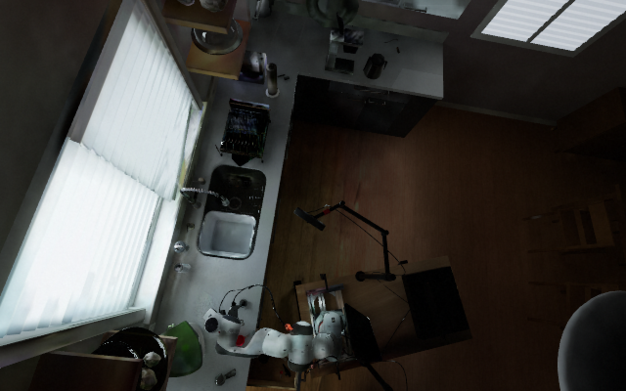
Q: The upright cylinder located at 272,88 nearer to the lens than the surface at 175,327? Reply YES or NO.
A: NO.
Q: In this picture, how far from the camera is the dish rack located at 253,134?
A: Approximately 2.06 m.
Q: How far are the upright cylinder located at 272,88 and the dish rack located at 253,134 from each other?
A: Approximately 0.43 m.
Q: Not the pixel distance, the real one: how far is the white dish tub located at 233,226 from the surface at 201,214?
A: Approximately 0.29 m.
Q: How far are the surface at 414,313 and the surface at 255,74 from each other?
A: Approximately 2.15 m.
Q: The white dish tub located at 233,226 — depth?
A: Approximately 2.20 m.
